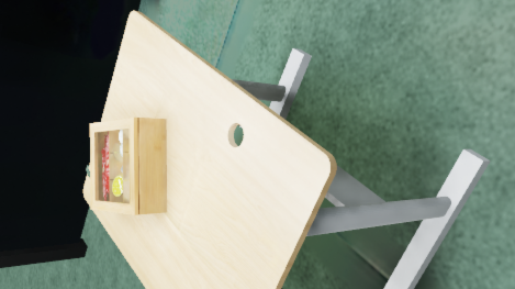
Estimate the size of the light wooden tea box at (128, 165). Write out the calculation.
Real size ≈ 22.9 cm
Edge pixels: (128, 117), (128, 214)
Size in the image = 214 − 117 = 97 px
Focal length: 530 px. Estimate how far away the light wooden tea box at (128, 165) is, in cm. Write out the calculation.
Depth = focal length × real size ÷ size in the image = 530 × 22.9 ÷ 97 = 125.1 cm
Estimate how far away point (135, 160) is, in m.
1.254
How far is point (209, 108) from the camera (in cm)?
118.4
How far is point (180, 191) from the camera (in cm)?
126.8
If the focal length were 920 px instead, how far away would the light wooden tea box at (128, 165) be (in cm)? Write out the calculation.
Depth = focal length × real size ÷ size in the image = 920 × 22.9 ÷ 97 = 217.2 cm
